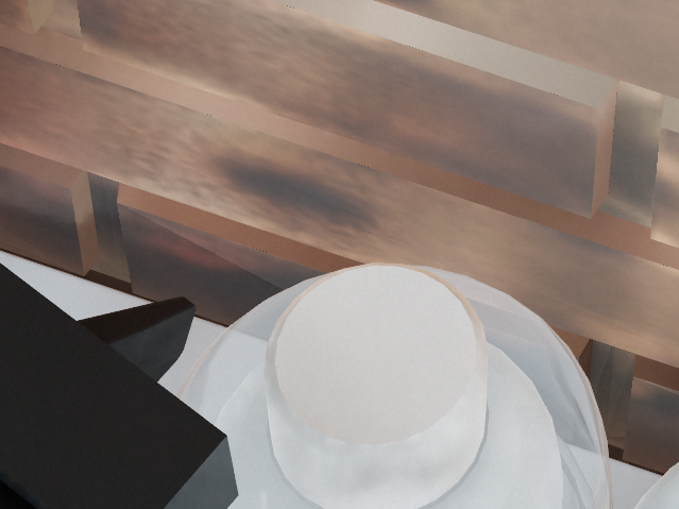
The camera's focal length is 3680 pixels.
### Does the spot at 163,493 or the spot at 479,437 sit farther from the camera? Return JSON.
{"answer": "spot at 479,437"}

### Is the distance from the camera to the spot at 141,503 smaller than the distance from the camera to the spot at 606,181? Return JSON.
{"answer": true}

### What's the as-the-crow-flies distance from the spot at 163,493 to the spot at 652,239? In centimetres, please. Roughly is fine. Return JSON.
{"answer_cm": 30}

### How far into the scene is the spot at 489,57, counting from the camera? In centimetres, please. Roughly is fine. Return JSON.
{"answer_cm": 72}

